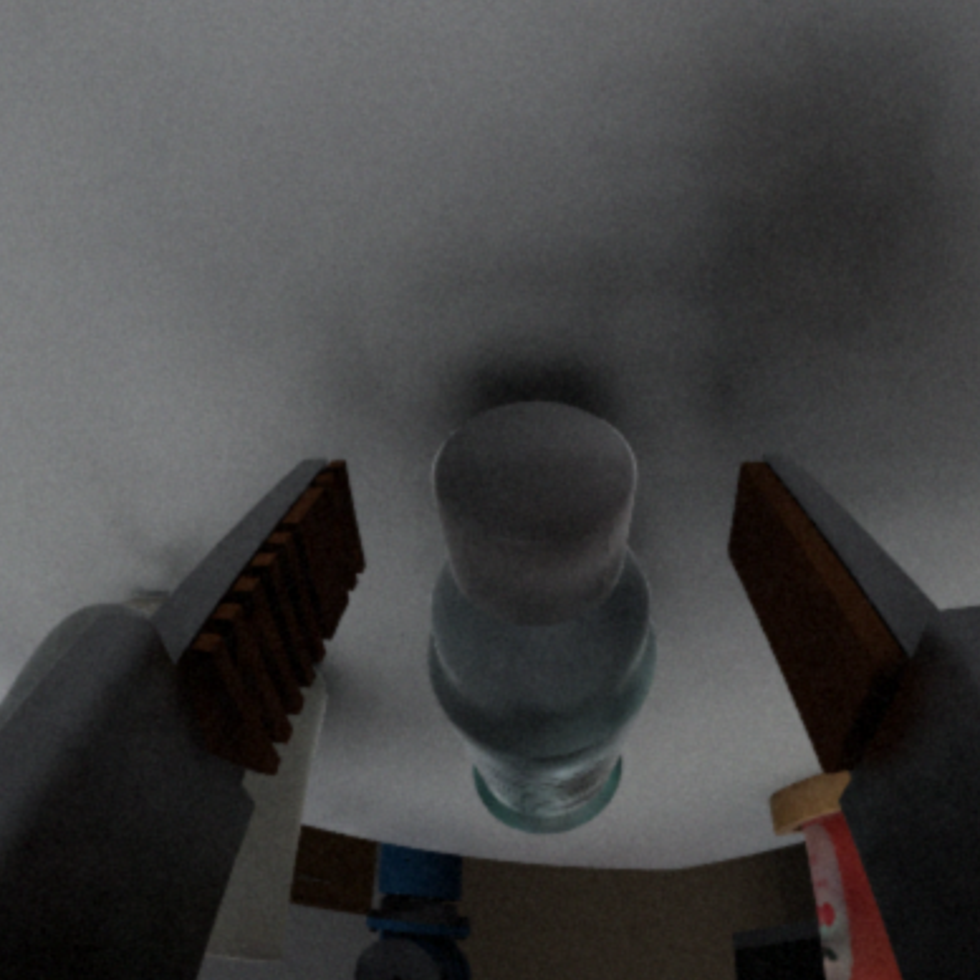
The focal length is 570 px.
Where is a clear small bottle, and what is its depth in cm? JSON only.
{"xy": [541, 690], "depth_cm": 8.1}
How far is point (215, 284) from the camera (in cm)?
6.9
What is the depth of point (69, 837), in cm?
2.1
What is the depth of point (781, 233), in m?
0.067
